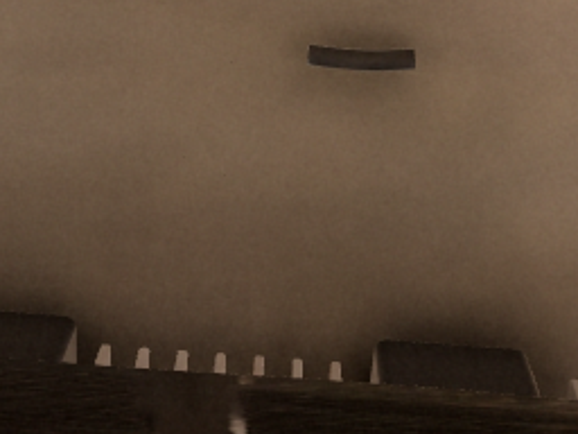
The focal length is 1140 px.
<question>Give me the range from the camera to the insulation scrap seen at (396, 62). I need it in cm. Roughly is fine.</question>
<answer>17 cm</answer>
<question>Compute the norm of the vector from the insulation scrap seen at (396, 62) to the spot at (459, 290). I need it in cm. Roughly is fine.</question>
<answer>4 cm</answer>
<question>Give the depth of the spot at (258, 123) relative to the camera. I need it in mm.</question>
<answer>178 mm</answer>
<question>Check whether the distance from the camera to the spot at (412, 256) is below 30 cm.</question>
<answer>yep</answer>
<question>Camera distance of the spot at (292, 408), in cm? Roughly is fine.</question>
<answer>16 cm</answer>
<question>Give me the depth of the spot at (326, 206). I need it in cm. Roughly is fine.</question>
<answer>18 cm</answer>
